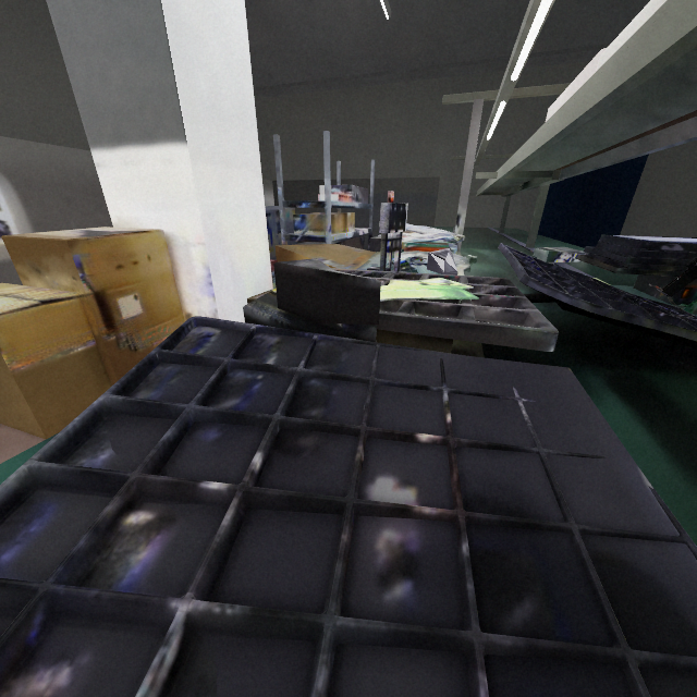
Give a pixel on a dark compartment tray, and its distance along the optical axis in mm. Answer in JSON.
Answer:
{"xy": [564, 418], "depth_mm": 329}

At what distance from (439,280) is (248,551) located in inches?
27.85

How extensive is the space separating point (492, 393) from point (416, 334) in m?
0.213

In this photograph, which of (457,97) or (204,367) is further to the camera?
(457,97)

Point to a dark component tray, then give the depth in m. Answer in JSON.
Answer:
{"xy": [594, 295], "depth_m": 0.649}

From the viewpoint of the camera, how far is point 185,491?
9.46 inches

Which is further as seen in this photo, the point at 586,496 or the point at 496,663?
the point at 586,496

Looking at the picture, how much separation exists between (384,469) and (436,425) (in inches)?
3.09

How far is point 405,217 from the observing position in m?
1.091

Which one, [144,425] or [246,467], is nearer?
[246,467]

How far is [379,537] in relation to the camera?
0.741 ft

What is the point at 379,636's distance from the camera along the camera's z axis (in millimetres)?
178

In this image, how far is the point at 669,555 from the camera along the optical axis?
0.223 meters

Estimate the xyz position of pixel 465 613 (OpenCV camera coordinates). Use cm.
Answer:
(7.4, 16.8, 19.0)

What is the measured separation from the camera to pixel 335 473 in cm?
26.5

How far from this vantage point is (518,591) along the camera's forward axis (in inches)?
7.92

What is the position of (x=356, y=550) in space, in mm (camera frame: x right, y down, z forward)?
(6, 147, 219)

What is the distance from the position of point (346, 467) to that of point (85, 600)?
0.186 metres

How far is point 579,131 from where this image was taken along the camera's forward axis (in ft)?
3.180
